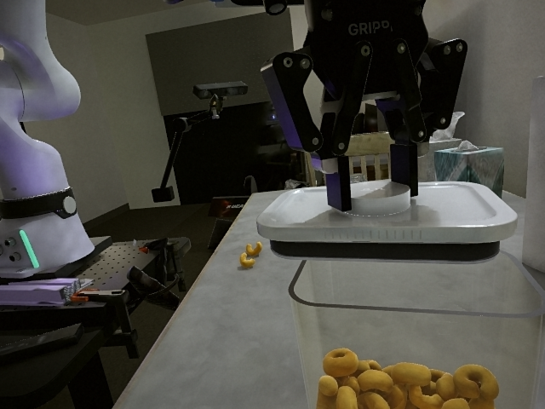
Am I right that the point at <38, 261> is closer to the camera than the white lid at pixel <305, 233>, or not? Answer yes or no.
No.
What's the distance from my viewpoint to the point at <19, 351>, in mm?
508
which of the point at <544, 208> and the point at <85, 275> does the camera see from farther away
point at <85, 275>
What's the distance from my viewpoint to the point at <235, 379>, in mm?
373
what is distance of the point at <538, 211> to the camera
Give it in mm.
493
What's the depth to the point at <148, 398>, in mm?
362
